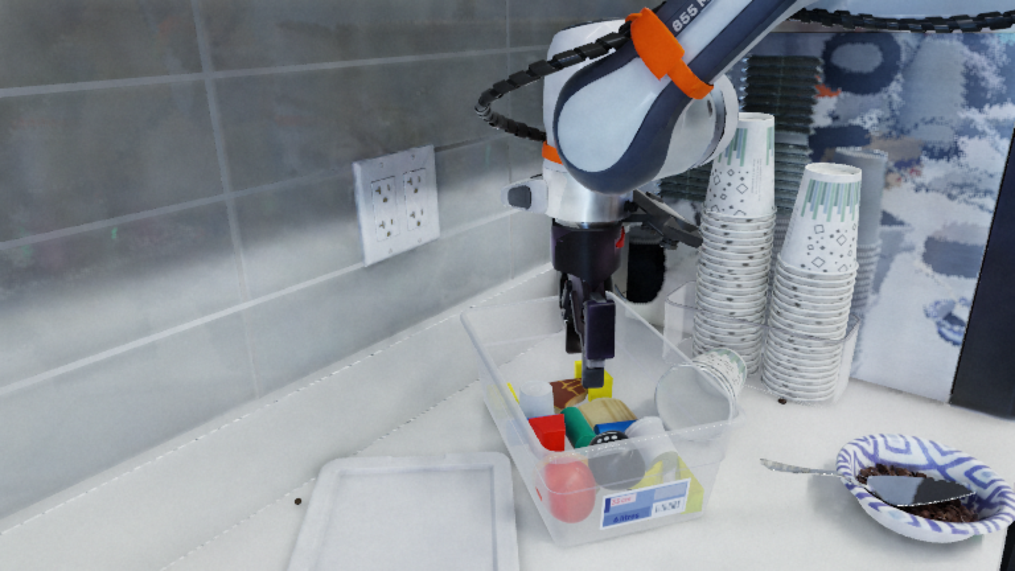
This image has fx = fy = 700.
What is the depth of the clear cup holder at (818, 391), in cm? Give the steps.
Actual span ≈ 23.1 cm
Opposite edges: (665, 322), (850, 364)
Span in the image = √((850 − 665)² + (364 − 322)²) = 190 px
Distance from the camera = focal length × actual span / span in the image = 700 × 23.1 / 190 = 85.1 cm
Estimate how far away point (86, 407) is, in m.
0.570
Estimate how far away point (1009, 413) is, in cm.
82.3
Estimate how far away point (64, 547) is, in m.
0.562
